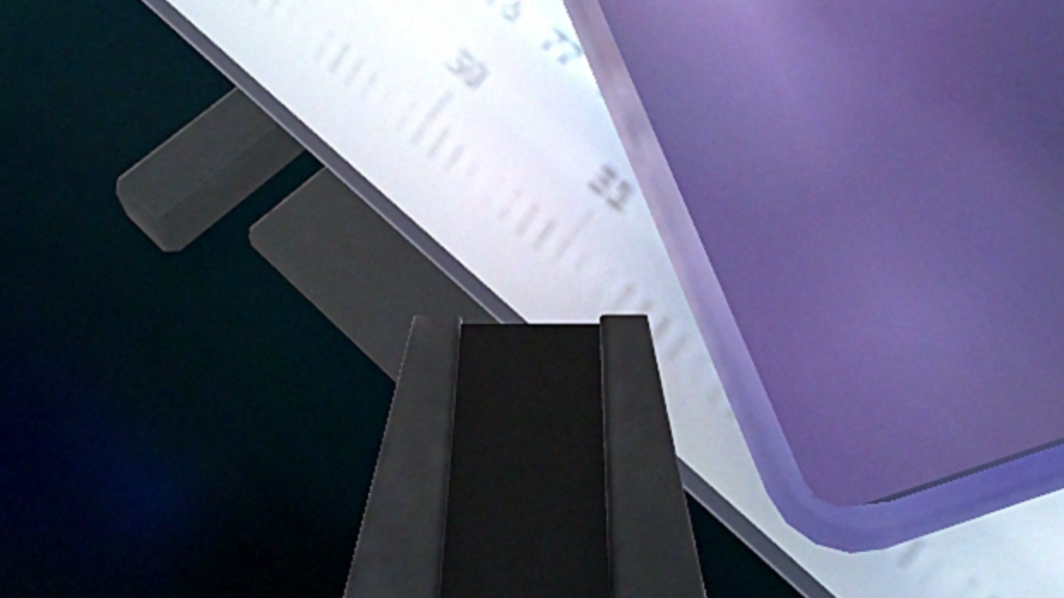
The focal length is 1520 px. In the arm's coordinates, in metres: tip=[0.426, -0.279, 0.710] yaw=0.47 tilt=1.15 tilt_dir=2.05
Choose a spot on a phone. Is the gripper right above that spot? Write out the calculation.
Phone: at (872, 105)
Where the gripper would land: below the image
Gap right in the image ≈ 0.037 m
Gap up in the image ≈ 0.035 m
Image right, in the arm's axes = (cos(yaw), sin(yaw)) = (cos(0.47), sin(0.47)) = (0.892, 0.453)
Image up, in the arm's axes = (-sin(yaw), cos(yaw)) = (-0.453, 0.892)
Move = gap right · image right + gap up · image up = 0.037 · (0.892, 0.453) + 0.035 · (-0.453, 0.892) = (0.017, 0.048) m
Target = tip + move = (0.426, -0.279) + (0.017, 0.048) = (0.443, -0.231) m
Distance to move = √(0.017² + 0.048²) = 0.051 m
Lined up (within 0.02 m)? 0.051 ≥ 0.02, so no
